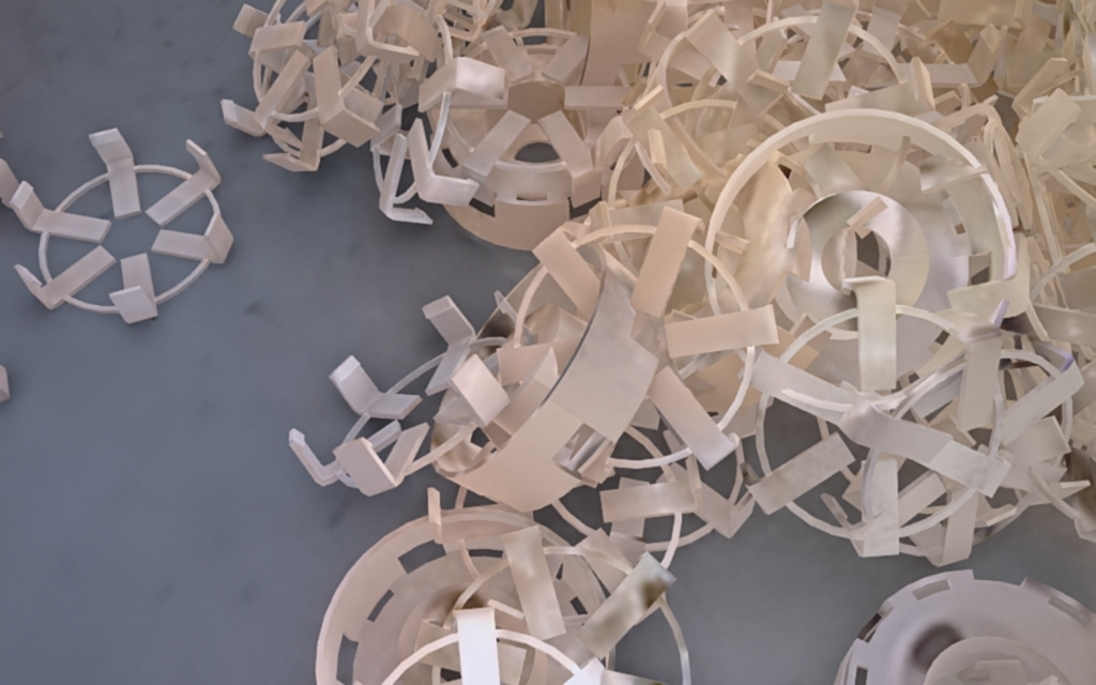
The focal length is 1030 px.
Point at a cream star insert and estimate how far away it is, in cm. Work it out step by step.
Position in the image: (121, 167)
Edges: (30, 289), (212, 163)
Apparent size = sqrt((212 - 30)^2 + (289 - 163)^2) = 221 px
Real size: about 6.5 cm
Depth = focal length * real size / apparent size = 1030 * 6.5 / 221 = 30.3 cm
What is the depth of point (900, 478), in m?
0.268
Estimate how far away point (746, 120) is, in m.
0.255
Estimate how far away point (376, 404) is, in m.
0.276
